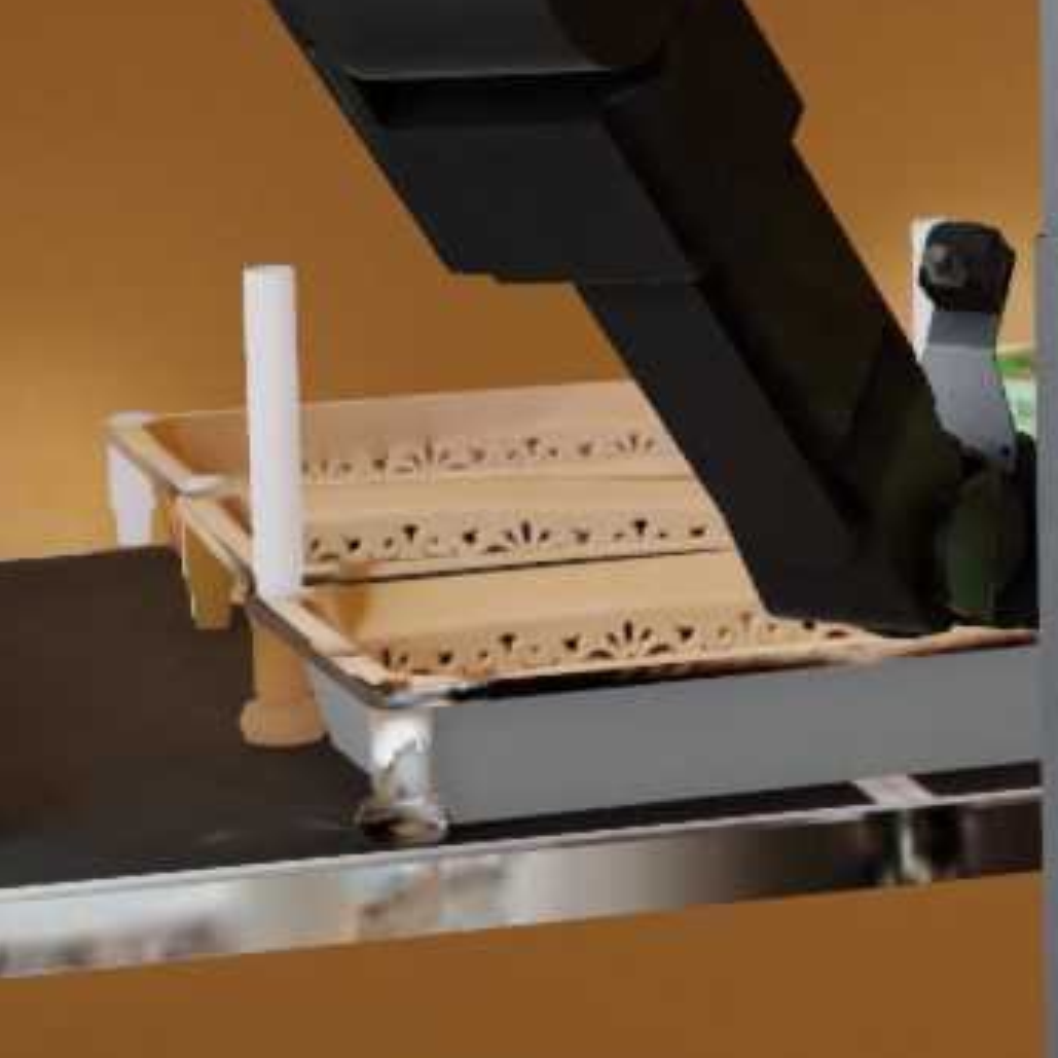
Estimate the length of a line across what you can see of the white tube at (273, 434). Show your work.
True span ≈ 12.7 cm
Endpoints: (268, 265), (279, 597)
Apparent span = sqrt((279 - 268)^2 + (597 - 265)^2) = 332 px
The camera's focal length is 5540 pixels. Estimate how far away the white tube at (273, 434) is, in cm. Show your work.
Distance = focal length * true span / apparent span = 5540 * 12.7 / 332 = 211.9 cm
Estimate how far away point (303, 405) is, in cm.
252.0
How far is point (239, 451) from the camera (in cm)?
250.1
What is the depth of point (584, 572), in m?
2.15
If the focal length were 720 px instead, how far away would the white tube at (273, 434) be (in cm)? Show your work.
Distance = focal length * true span / apparent span = 720 * 12.7 / 332 = 27.5 cm
